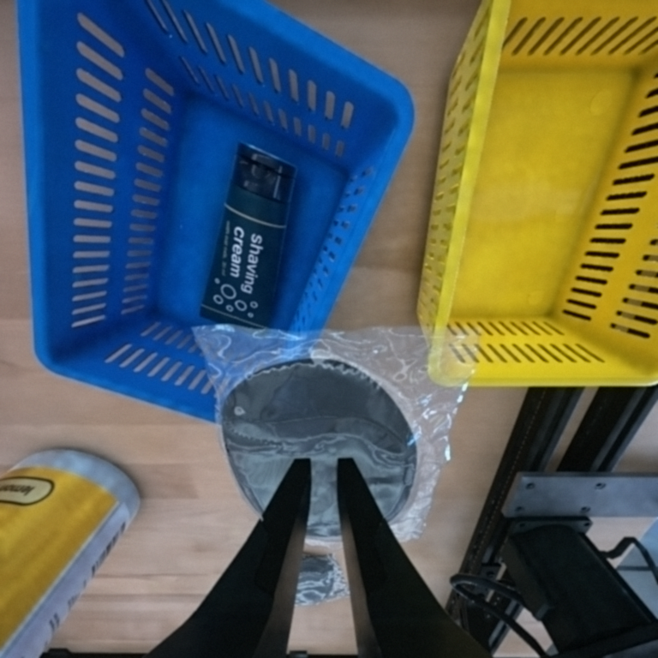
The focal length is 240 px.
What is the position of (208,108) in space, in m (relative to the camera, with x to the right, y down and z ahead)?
(-0.060, -0.110, 0.118)

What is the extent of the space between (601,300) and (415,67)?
0.15 metres

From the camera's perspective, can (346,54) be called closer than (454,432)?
Yes

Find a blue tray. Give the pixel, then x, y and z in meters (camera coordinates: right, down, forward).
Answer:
[188, 188], at (-0.077, -0.077, 0.132)

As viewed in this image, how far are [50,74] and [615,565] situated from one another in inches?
23.09

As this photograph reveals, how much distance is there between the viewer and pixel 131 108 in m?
0.10

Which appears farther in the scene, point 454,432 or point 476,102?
point 454,432

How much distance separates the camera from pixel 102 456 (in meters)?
0.21

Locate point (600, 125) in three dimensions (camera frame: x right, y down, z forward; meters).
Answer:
(0.137, -0.103, 0.121)

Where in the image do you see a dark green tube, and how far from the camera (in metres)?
(229,280), 0.137 metres

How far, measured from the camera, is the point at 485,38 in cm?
6.9

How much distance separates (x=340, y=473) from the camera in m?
0.09

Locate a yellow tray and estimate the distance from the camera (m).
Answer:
[509,256], 0.145 m

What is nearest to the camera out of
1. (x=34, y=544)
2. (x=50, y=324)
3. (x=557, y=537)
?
(x=50, y=324)

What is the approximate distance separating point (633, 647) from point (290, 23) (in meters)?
0.35

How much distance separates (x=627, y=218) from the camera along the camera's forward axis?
119 millimetres

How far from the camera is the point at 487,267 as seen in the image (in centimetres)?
14.7

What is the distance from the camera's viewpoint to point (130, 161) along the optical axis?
0.347 ft

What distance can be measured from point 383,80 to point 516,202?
10.9cm

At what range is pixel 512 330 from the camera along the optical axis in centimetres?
14.5
